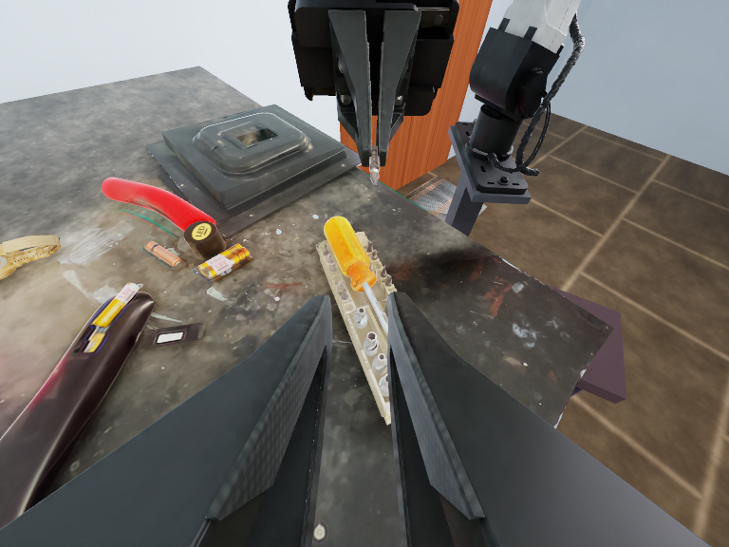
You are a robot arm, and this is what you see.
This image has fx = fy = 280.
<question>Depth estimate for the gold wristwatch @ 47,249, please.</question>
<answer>Approx. 30.9 cm.</answer>
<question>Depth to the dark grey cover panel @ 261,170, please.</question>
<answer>Approx. 38.9 cm.</answer>
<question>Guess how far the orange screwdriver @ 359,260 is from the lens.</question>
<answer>Approx. 26.5 cm.</answer>
